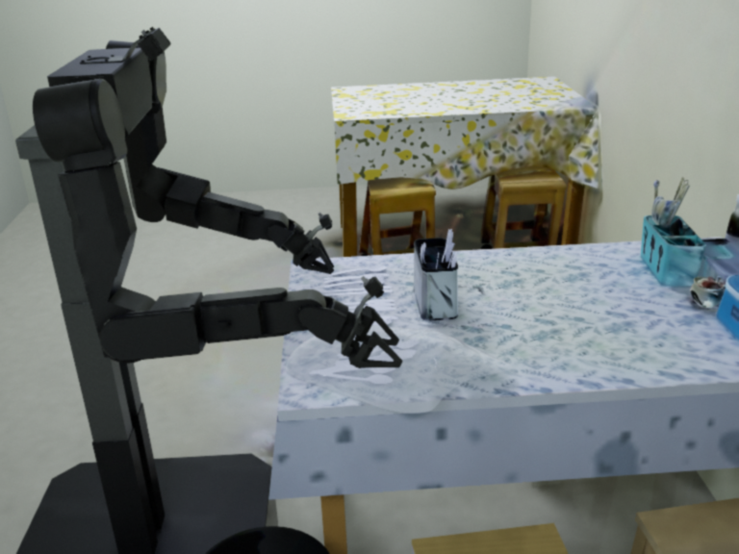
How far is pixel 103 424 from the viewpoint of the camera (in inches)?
66.42

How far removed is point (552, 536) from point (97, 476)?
125.0 centimetres

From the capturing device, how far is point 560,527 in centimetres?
223.3

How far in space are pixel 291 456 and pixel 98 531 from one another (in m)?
0.716

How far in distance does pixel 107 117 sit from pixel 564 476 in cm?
112.4

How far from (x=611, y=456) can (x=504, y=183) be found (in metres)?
2.160

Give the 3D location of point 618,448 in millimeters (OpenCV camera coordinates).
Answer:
(510, 352, 1588)

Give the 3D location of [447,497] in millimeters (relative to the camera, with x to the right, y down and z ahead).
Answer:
(239, 673, 2358)

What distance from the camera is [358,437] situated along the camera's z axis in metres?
1.539

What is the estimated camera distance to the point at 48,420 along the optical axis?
2.781 metres

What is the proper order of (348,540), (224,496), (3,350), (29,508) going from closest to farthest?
(224,496) < (348,540) < (29,508) < (3,350)

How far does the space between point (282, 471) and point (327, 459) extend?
0.095 m

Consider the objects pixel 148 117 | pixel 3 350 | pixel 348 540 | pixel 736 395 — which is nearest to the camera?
pixel 736 395

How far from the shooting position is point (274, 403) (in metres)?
2.830

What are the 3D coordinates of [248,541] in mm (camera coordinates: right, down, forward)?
(-249, 547, 1596)

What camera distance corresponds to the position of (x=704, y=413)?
1568mm

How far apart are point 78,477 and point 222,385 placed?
33.97 inches

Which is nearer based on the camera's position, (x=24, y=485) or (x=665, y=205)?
(x=665, y=205)

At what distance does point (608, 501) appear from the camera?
7.614 ft

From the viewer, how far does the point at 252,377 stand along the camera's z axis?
117.67 inches

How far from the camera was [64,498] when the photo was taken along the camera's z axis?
2.058m

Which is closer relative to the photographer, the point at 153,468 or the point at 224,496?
the point at 153,468

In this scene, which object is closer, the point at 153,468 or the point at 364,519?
the point at 153,468
